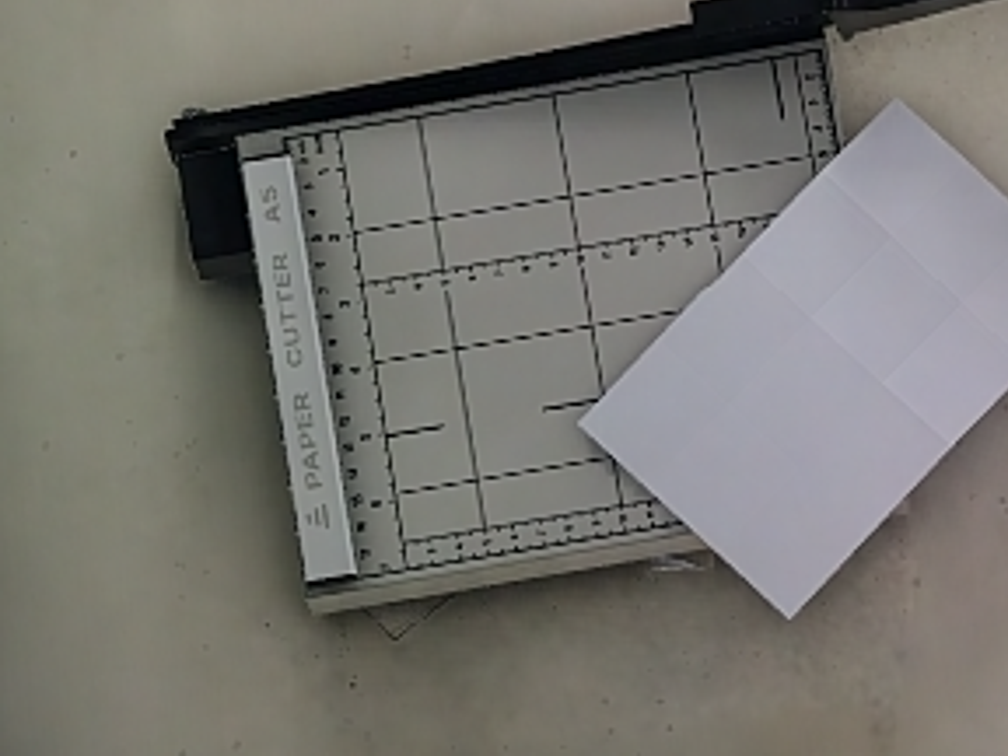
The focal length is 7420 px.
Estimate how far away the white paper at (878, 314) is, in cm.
277.2
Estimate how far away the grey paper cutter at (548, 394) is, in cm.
279.0
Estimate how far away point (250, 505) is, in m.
2.723
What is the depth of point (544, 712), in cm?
270.5
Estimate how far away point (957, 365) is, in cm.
271.0
